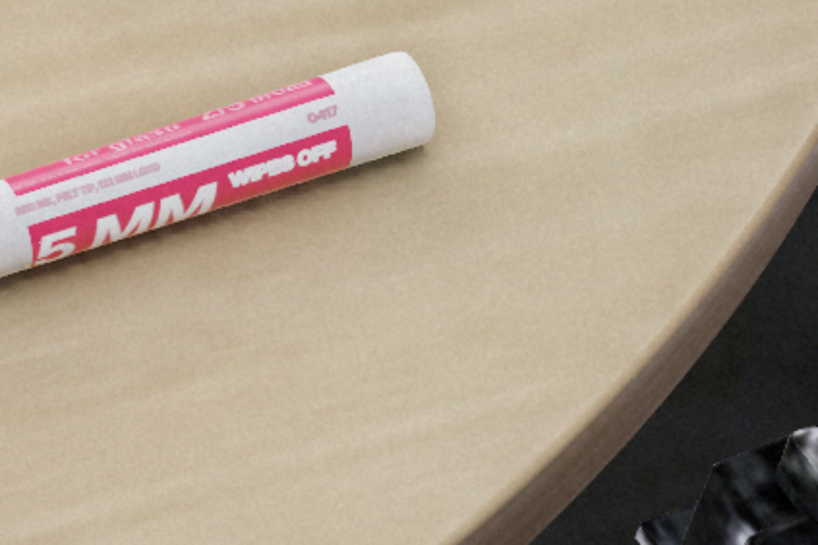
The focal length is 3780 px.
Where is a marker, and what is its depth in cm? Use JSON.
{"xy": [393, 97], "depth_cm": 70.0}
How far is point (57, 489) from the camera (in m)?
0.659
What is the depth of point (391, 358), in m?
0.683
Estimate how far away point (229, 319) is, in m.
0.686
